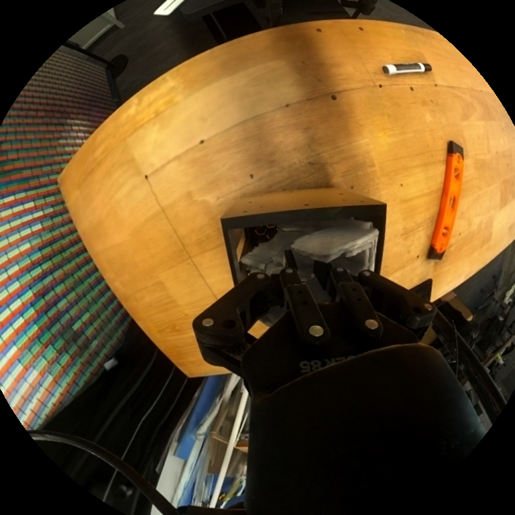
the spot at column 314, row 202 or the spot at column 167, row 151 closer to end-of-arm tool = the spot at column 314, row 202
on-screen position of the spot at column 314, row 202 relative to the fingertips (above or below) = above
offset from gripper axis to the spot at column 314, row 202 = 1 cm right, then 5 cm up
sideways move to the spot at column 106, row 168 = 30 cm left
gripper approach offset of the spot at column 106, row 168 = 12 cm
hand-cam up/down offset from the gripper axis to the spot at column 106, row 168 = 11 cm up
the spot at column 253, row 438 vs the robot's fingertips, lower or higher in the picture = lower
